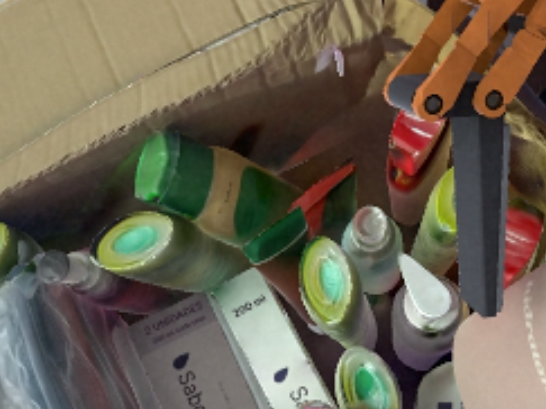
> Estimate, in the real 3D scene, the distance from the green bottle at (131, 239) to the spot at (57, 52).
(A) 197 mm
(B) 126 mm
(C) 80 mm
(B) 126 mm
> please estimate depth for the spot at (151, 1)
(A) 1061 mm
(B) 530 mm
(B) 530 mm
> Need depth of the spot at (84, 133) from the camera.
(A) 498 mm
(B) 170 mm
(C) 291 mm
(D) 99 mm
(A) 498 mm
> How far apart, point to point, are the spot at (151, 1) and the spot at (189, 7)?
(A) 42 mm
(B) 25 mm
(B) 25 mm
